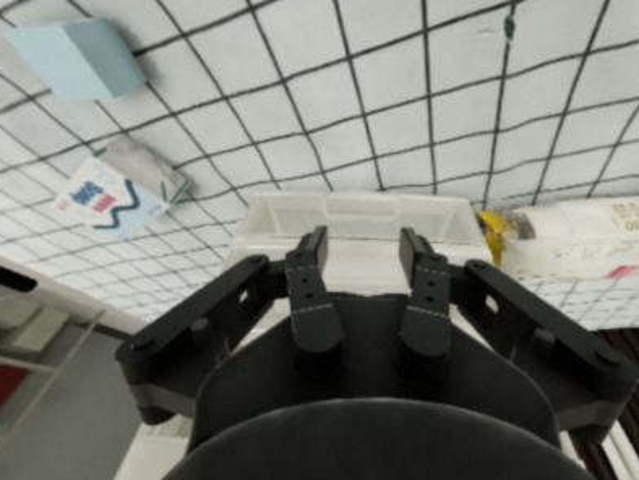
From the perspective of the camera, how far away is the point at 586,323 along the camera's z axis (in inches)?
15.12

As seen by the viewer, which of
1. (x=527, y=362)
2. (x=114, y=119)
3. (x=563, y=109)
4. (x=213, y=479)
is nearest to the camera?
(x=213, y=479)

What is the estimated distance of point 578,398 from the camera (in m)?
0.054

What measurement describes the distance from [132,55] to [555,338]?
263mm

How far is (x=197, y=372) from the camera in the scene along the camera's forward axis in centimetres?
7.5

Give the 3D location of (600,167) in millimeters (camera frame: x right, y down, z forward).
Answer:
(247, -65, 165)

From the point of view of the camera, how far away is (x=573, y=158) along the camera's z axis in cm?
16.3

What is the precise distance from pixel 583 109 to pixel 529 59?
0.064m

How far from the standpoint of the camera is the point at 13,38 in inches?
5.59

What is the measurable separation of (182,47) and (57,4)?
0.201ft

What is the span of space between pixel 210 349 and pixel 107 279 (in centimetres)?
45.7

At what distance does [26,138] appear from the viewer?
235 millimetres

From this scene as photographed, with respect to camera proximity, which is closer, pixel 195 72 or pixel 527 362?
pixel 527 362

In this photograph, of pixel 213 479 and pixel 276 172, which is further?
pixel 276 172

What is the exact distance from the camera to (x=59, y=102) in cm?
20.6

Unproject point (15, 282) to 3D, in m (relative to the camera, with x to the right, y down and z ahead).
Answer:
(-1.185, 0.142, 1.202)

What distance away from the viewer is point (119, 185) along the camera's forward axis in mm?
216
